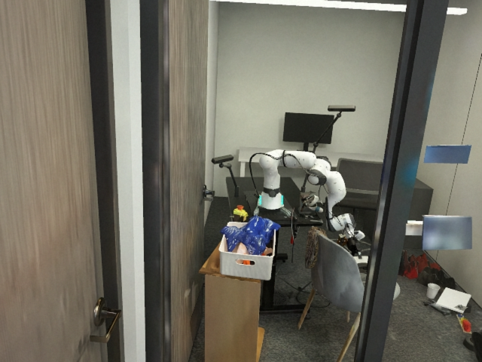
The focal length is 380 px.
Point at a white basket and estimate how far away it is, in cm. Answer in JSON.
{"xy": [264, 264], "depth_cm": 199.8}
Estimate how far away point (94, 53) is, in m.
1.083
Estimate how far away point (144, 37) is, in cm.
137.5
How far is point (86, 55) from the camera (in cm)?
106.8
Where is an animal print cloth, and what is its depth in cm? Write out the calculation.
Position in the image: (310, 253)
Edge pixels: (305, 263), (320, 228)
Apparent size = sqrt((320 - 305)^2 + (263 - 228)^2) = 38 px
Physical size ≈ 23.2 cm
Distance from the camera = focal length * physical size / apparent size = 380 * 23.2 / 38 = 232.0 cm
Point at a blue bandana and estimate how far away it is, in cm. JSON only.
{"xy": [254, 234], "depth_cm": 217.5}
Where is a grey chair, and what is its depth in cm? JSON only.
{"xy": [333, 276], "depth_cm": 224.0}
